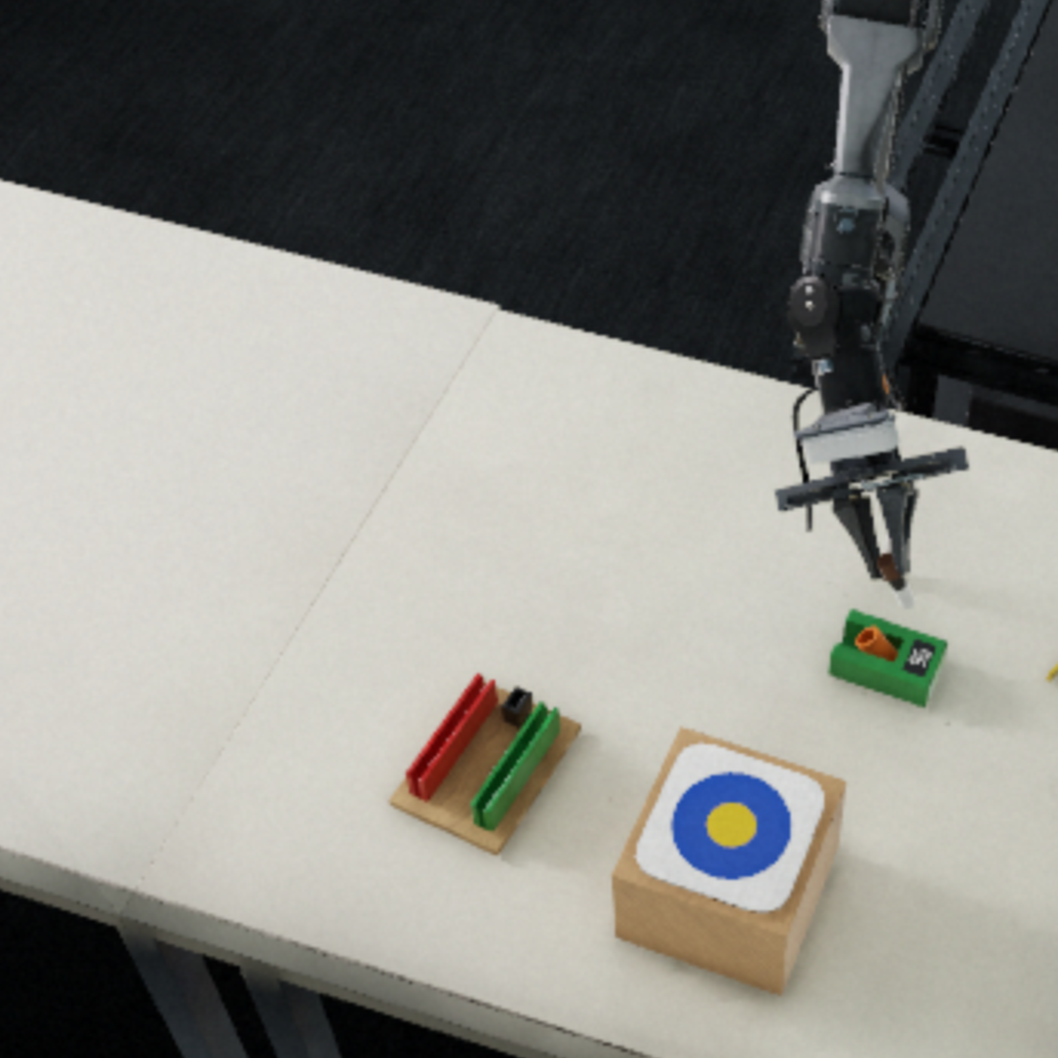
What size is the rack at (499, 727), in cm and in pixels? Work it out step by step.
Actual size ≈ 13.6 cm
Edges: (442, 829), (531, 692)
Apparent size = sqrt((531 - 442)^2 + (829 - 692)^2) = 163 px
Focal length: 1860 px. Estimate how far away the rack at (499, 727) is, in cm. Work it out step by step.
Distance from the camera = focal length * actual size / apparent size = 1860 * 13.6 / 163 = 155.2 cm
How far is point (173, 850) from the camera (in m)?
1.507
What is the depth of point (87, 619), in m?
1.649
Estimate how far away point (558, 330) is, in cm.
190.4
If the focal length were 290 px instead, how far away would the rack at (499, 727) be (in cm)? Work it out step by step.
Distance from the camera = focal length * actual size / apparent size = 290 * 13.6 / 163 = 24.2 cm
